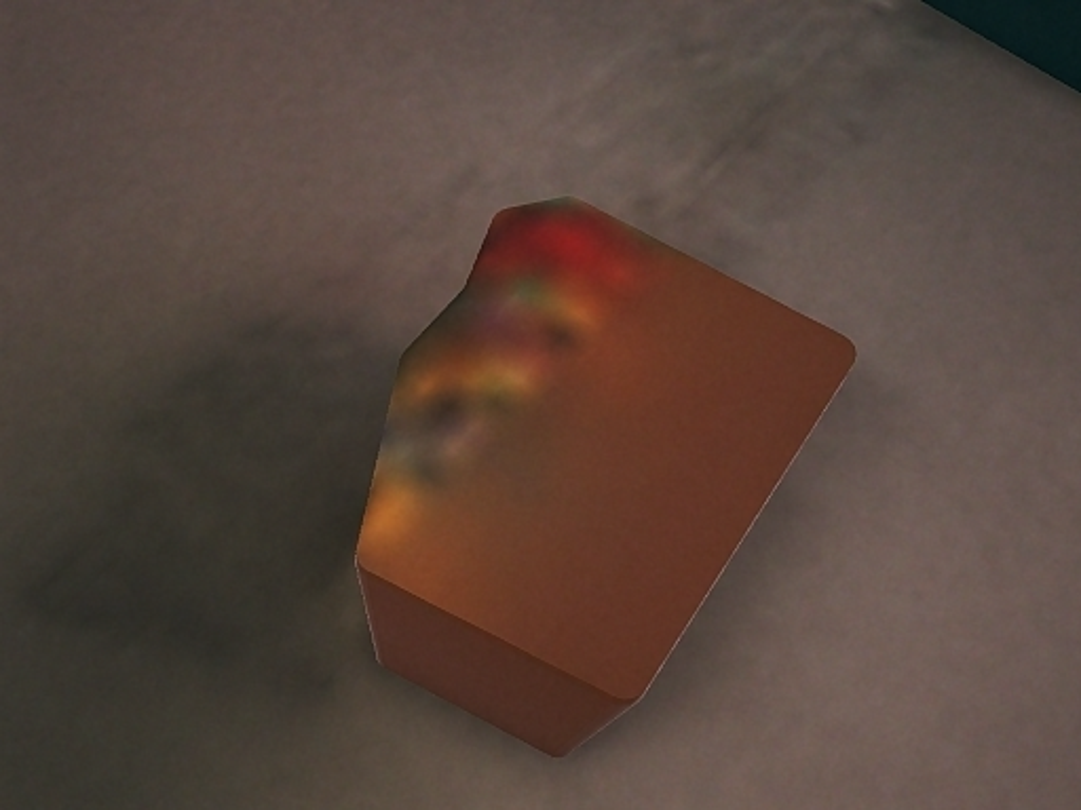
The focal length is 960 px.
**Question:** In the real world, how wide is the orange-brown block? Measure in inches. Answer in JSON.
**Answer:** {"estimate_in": 5}

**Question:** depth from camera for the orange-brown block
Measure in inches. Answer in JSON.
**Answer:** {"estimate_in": 14}

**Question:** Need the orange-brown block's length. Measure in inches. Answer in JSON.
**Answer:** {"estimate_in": 8}

